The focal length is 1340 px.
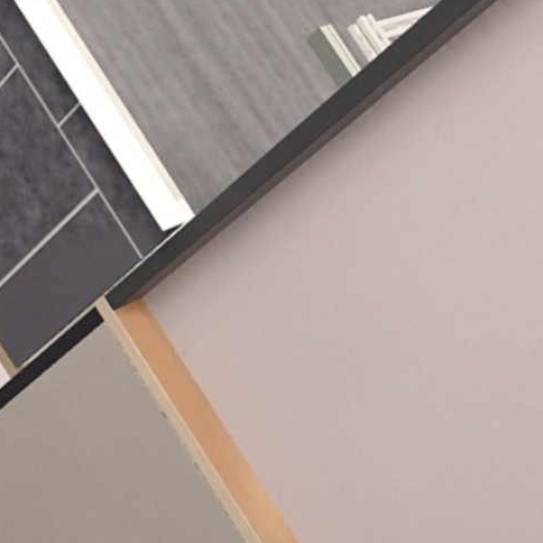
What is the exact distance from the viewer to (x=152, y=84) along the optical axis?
200.9 centimetres

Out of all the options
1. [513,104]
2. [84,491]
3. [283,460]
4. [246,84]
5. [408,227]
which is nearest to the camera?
[513,104]

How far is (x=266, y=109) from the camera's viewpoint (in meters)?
2.161

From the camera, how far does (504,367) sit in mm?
765

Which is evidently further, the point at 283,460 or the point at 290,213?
the point at 283,460

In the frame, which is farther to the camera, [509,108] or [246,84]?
[246,84]

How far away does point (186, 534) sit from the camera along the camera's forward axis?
35.94 inches

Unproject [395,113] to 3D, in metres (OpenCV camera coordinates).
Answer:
(0.070, -0.089, 0.760)

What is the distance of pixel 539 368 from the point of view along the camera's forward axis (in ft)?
2.468

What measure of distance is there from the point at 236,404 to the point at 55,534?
7.97 inches

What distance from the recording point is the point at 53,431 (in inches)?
37.93

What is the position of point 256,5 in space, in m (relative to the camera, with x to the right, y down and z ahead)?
(-0.026, -0.452, 2.289)

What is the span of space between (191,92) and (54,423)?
116.4 cm

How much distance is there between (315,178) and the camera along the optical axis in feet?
2.638

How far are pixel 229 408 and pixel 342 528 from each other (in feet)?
0.359

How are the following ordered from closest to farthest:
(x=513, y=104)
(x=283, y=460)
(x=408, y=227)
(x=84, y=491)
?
(x=513, y=104), (x=408, y=227), (x=283, y=460), (x=84, y=491)

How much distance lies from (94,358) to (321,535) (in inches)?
7.67

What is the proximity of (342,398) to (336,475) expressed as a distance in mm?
55

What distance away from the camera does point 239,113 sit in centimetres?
211.0

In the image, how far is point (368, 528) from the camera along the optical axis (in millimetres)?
857

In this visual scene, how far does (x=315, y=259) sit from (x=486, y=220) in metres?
0.121

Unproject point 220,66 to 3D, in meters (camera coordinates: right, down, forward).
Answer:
(-0.081, -0.325, 2.139)
